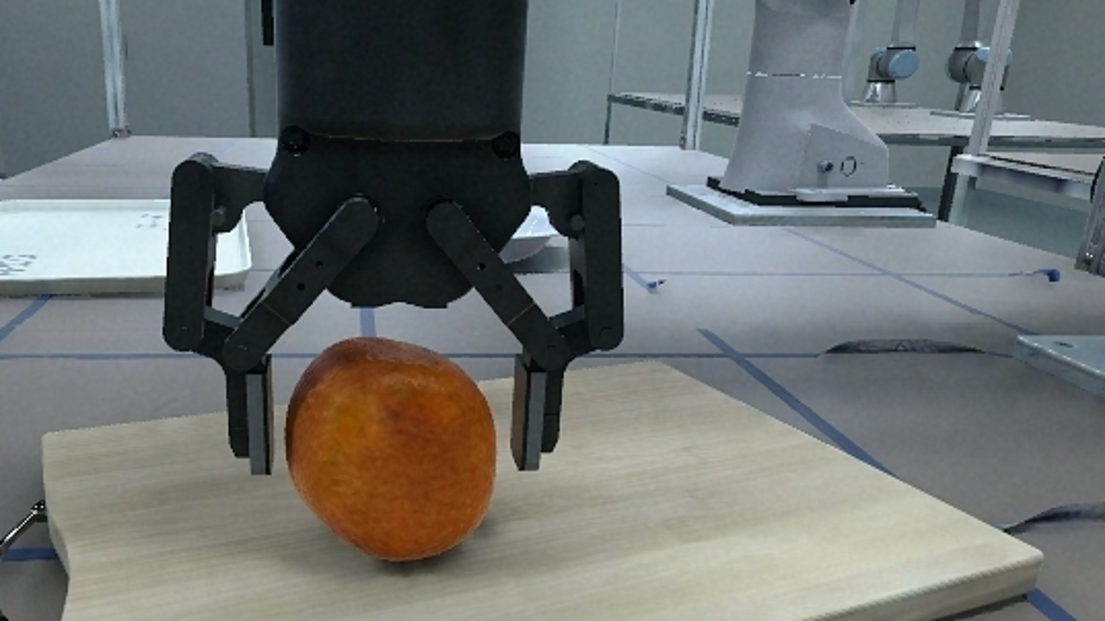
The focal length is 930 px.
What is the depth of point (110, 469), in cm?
38.1
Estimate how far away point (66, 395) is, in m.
0.510
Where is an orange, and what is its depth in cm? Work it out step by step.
Position in the image: (400, 455)
Edge pixels: (390, 339), (390, 561)
Size in the image = 561 - 339 = 222 px
Actual size ~ 7.3 cm
Distance from the camera = focal length * actual size / size in the image = 930 * 7.3 / 222 = 30.6 cm
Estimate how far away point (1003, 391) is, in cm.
56.1
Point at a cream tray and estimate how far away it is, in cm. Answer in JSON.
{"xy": [75, 256], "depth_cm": 81.8}
